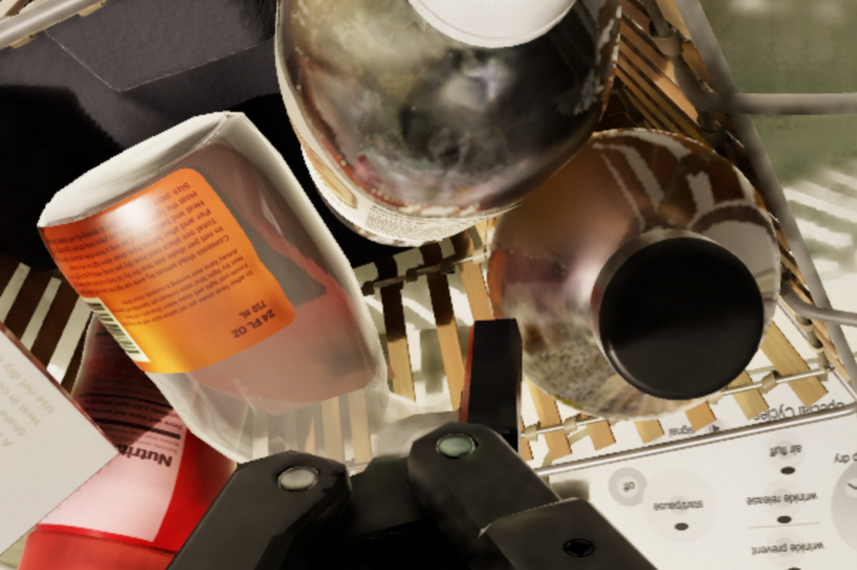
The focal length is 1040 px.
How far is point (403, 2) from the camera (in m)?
0.16
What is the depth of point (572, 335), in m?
0.22
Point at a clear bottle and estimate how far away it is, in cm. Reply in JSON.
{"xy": [190, 285], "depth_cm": 30.5}
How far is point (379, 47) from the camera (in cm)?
17.0
